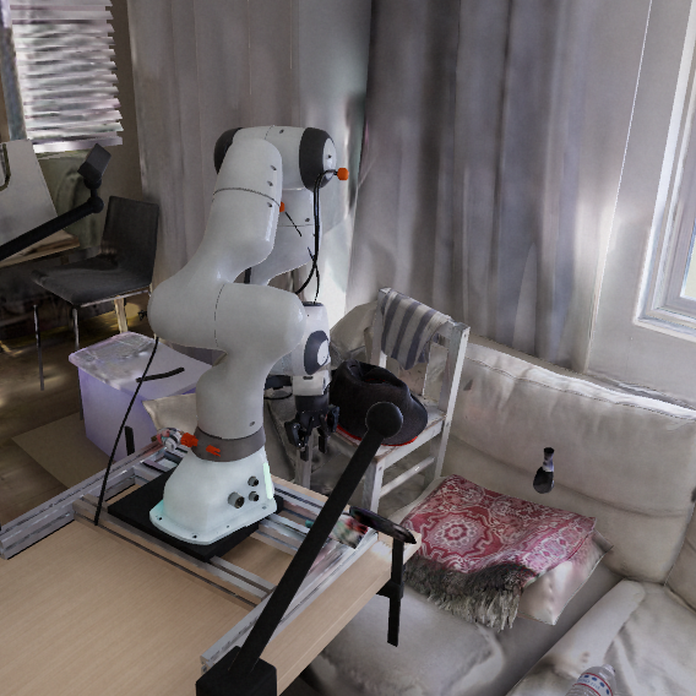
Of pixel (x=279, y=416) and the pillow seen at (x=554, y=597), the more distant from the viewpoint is pixel (x=279, y=416).
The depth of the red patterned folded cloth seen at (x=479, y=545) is one hundred seventy-six centimetres.
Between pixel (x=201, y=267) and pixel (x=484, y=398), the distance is one hundred one centimetres.
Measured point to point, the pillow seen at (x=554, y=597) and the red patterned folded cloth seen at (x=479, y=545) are twenty-three centimetres apart.
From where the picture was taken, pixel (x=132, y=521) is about one hundred thirty-two centimetres away.
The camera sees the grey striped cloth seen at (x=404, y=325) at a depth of one hundred ninety-five centimetres.
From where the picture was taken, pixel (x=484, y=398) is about two hundred two centimetres away.
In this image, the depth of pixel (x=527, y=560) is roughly one hundred fifty-eight centimetres.
